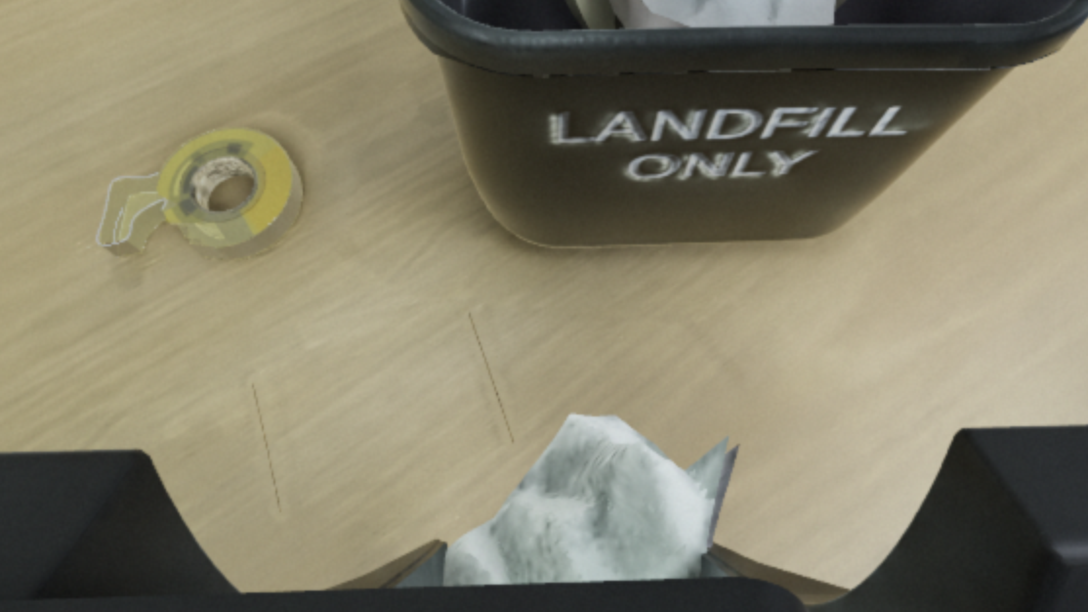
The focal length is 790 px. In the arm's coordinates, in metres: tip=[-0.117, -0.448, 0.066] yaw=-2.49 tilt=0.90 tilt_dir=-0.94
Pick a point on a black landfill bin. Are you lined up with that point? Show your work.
Black landfill bin: pixel (960, 2)
Spot straight below the gripper: (554, 562)
Error right in the image ≈ 0.141 m
Error up in the image ≈ 0.170 m
Image right, in the arm's axes = (cos(yaw), sin(yaw)) = (cos(-2.49), sin(-2.49)) = (-0.795, -0.606)
Image up, in the arm's axes = (-sin(yaw), cos(yaw)) = (0.606, -0.795)
Move = error right · image right + error up · image up = 0.141 · (-0.795, -0.606) + 0.170 · (0.606, -0.795) = (-0.009, -0.221) m
Target = tip + move = (-0.117, -0.448) + (-0.009, -0.221) = (-0.126, -0.669) m
Distance to move = √((-0.009)² + (-0.221)²) = 0.221 m
Lined up (within 0.02 m)? 0.221 ≥ 0.02, so no
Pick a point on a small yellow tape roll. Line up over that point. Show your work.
Small yellow tape roll: pixel (161, 200)
Spot straight below the gripper: (554, 562)
Error right in the image ≈ -0.160 m
Error up in the image ≈ 0.140 m
Image right, in the arm's axes = (cos(yaw), sin(yaw)) = (cos(-2.49), sin(-2.49)) = (-0.795, -0.606)
Image up, in the arm's axes = (-sin(yaw), cos(yaw)) = (0.606, -0.795)
Move = error right · image right + error up · image up = -0.160 · (-0.795, -0.606) + 0.140 · (0.606, -0.795) = (0.212, -0.014) m
Target = tip + move = (-0.117, -0.448) + (0.212, -0.014) = (0.095, -0.462) m
Distance to move = √(0.212² + (-0.014)²) = 0.212 m
Lined up before moving (within 0.02 m)? 0.212 ≥ 0.02, so no
